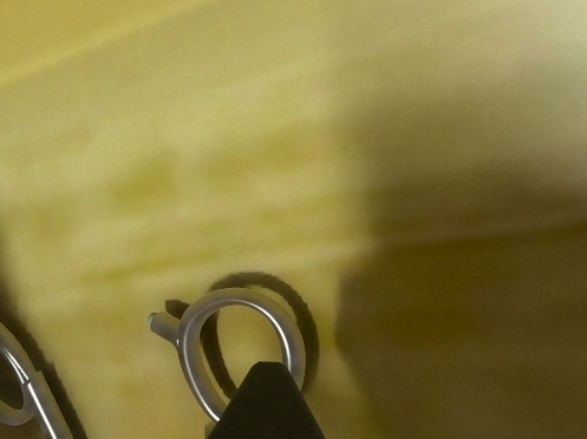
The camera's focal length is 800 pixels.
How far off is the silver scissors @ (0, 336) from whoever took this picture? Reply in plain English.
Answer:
Roughly 17.5 centimeters.
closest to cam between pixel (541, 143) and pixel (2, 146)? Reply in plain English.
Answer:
Pretty sure it's pixel (541, 143).
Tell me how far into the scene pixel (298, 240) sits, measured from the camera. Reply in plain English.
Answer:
Pixel (298, 240) sits about 13.8 centimeters away.
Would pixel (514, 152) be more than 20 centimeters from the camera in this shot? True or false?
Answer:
false
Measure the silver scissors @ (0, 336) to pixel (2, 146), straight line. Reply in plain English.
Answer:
Estimated: 4.2 centimeters.
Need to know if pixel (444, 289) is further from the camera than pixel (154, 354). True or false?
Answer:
false
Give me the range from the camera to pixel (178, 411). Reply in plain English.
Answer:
About 16.4 centimeters from the camera.
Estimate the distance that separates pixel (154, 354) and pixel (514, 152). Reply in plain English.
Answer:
Somewhere around 8.4 centimeters.
